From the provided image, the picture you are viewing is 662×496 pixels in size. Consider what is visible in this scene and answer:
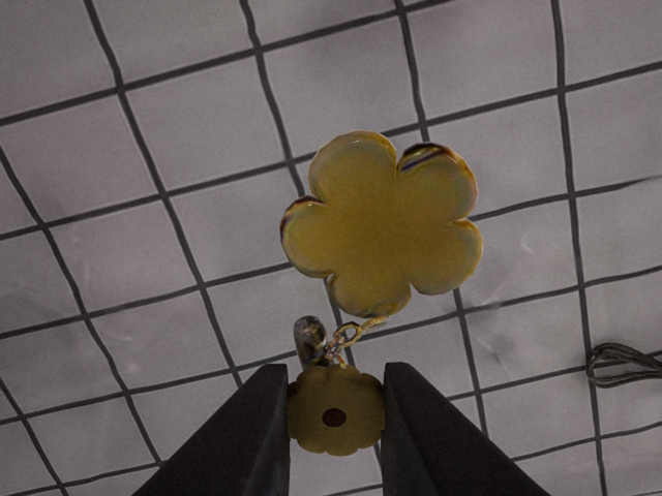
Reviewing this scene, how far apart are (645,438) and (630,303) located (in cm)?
7.0

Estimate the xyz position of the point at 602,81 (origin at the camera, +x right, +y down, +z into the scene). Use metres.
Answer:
(0.090, -0.055, 0.202)

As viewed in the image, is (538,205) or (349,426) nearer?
(349,426)

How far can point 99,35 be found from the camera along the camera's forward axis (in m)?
0.194

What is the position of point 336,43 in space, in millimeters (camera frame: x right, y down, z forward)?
(2, -64, 194)

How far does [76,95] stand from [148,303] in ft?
0.261

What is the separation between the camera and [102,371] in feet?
0.814

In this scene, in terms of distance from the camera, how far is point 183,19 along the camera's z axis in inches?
7.58

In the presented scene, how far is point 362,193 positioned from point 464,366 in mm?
200

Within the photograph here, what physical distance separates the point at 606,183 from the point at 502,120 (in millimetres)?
45

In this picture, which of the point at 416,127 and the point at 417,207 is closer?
the point at 417,207

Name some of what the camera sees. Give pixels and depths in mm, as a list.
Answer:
- dark cord necklace [658, 375]: 246 mm

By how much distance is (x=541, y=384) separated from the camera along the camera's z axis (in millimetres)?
254

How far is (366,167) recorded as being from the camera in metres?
0.062

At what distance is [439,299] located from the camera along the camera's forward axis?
0.237 metres

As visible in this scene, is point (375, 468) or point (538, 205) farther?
point (375, 468)

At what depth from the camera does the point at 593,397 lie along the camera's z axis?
0.257 meters

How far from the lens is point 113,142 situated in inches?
8.11
